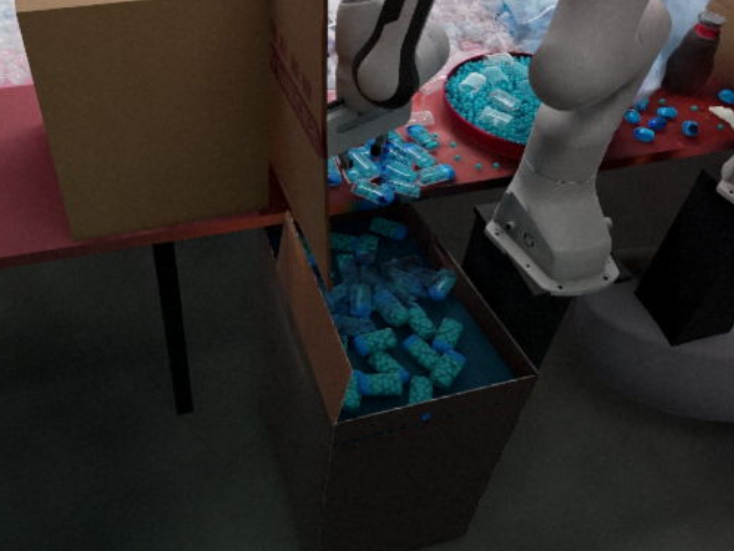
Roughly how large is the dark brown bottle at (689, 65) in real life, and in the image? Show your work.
True size ≈ 14.6 cm
Endpoints: (679, 95), (704, 26)
Size in pixels = √((704 - 679)² + (95 - 26)²) = 73 px
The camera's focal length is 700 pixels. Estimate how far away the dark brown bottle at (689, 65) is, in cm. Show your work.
Distance = focal length · true size / size in pixels = 700 · 14.6 / 73 = 140.0 cm
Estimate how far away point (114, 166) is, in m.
1.046
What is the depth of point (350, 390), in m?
1.122
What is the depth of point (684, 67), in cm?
144.3
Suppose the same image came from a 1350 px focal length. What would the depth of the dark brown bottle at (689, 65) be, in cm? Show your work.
Distance = focal length · true size / size in pixels = 1350 · 14.6 / 73 = 270.0 cm
